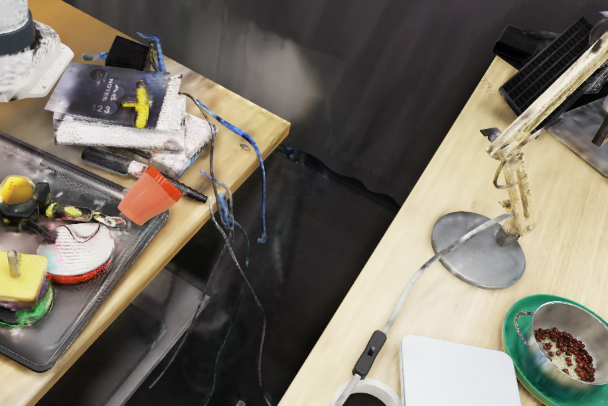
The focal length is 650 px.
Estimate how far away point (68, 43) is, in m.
1.361
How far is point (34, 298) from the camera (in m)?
0.859
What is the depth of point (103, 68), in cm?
121.1
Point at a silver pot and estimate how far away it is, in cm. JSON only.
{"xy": [560, 383], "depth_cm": 82.0}
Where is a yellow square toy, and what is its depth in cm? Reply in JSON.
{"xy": [20, 277], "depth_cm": 87.3}
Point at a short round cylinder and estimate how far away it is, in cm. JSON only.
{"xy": [91, 246], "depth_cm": 95.4}
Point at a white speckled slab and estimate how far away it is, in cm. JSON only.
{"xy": [171, 107], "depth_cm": 117.7}
